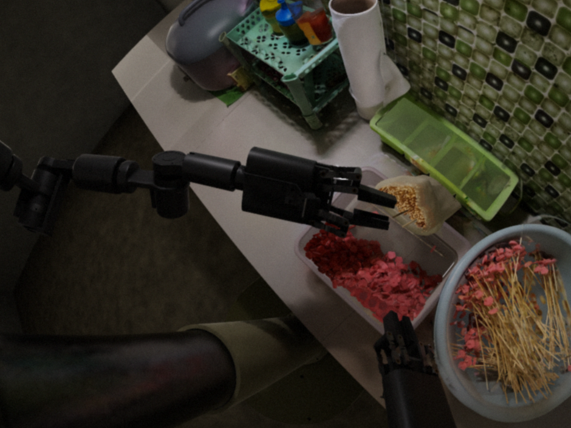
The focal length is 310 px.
Which is nearer to us in this shot, the red sauce pouch at (304, 10) or the mint green rack at (310, 57)?
Answer:
The red sauce pouch
Distance from the mint green rack at (310, 57) to the spot at pixel (208, 405)?
Answer:
~65.7 cm
Between the green box at (482, 176) and the white paper towel roll at (364, 51), how far is it?
Answer:
~31.6 cm
Can you see whether the spot at pixel (163, 240) or the green box at (482, 176) is farther from the camera?
Answer:
The spot at pixel (163, 240)
Please report the distance between the lens and the white paper towel roll at (364, 51).
Answer:
~47.3 cm
